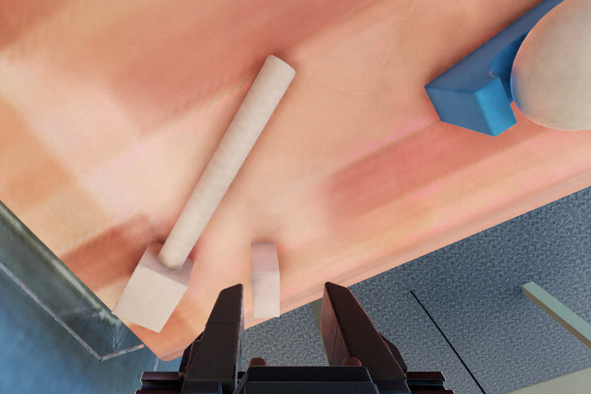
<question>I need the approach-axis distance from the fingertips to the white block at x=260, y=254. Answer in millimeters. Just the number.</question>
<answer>31</answer>
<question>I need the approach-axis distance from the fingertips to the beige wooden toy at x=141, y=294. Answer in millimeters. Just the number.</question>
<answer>14</answer>
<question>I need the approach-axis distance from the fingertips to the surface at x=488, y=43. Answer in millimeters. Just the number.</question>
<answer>39</answer>
